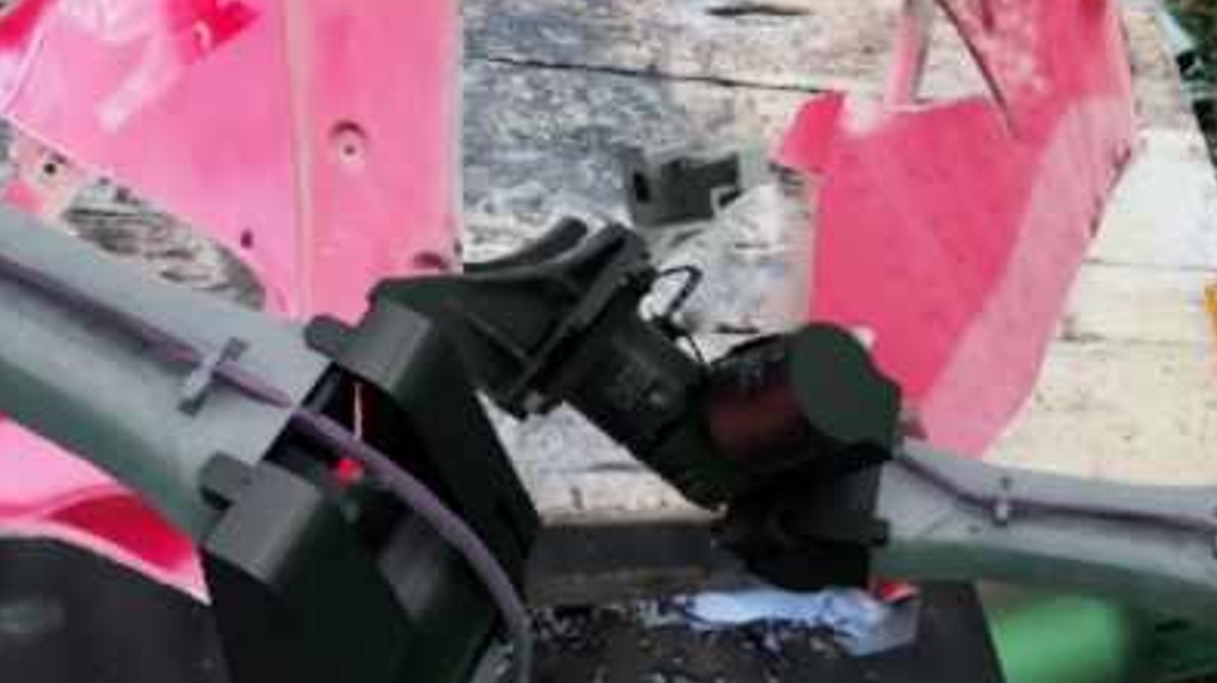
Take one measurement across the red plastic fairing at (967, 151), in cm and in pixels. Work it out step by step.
Physical size ≈ 24.4 cm
Opposite edges: (809, 99), (1108, 198)
Apparent size = sqrt((1108 - 809)^2 + (198 - 99)^2) = 315 px
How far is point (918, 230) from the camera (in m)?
1.000
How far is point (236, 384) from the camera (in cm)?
38.6
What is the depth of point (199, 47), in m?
0.666
